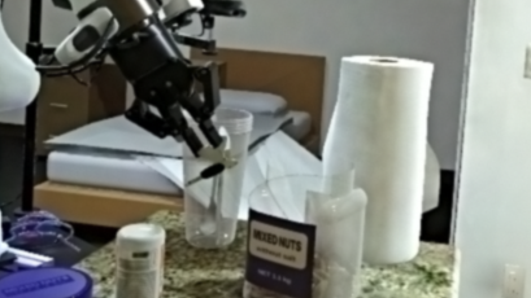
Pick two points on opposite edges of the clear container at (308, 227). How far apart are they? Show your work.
True size: about 13.8 cm
Edge pixels: (246, 233), (362, 242)
Apparent size = sqrt((362 - 246)^2 + (242 - 233)^2) = 116 px
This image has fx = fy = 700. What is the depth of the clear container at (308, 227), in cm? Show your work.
Distance from the camera = focal length * true size / apparent size = 700 * 13.8 / 116 = 83.3 cm
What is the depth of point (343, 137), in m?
0.993
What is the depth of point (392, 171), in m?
0.965
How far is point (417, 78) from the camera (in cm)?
97.2
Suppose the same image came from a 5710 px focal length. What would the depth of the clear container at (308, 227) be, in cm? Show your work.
Distance from the camera = focal length * true size / apparent size = 5710 * 13.8 / 116 = 679.3 cm
